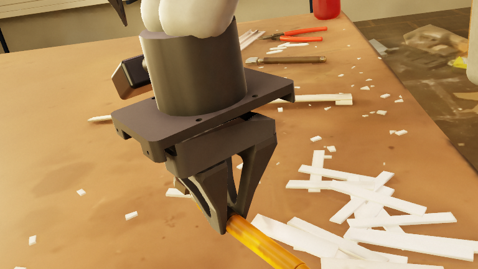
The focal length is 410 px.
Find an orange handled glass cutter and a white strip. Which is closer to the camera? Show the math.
Orange handled glass cutter: at (238, 228), depth ≈ 28.1 cm
White strip: at (433, 217), depth ≈ 35.2 cm
Comparison: 28.1 < 35.2
Answer: orange handled glass cutter
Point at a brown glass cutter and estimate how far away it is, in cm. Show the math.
Location: (295, 60)
Opposite edges: (245, 61), (326, 58)
Span in the image = sqrt((326 - 245)^2 + (61 - 58)^2) = 81 px
Physical span ≈ 17.0 cm
Depth = focal length * physical span / span in the image = 410 * 17.0 / 81 = 86.0 cm
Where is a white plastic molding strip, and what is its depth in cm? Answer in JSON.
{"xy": [251, 37], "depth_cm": 110.2}
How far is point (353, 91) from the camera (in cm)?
65.3
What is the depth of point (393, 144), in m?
0.483
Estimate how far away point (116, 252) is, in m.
0.378
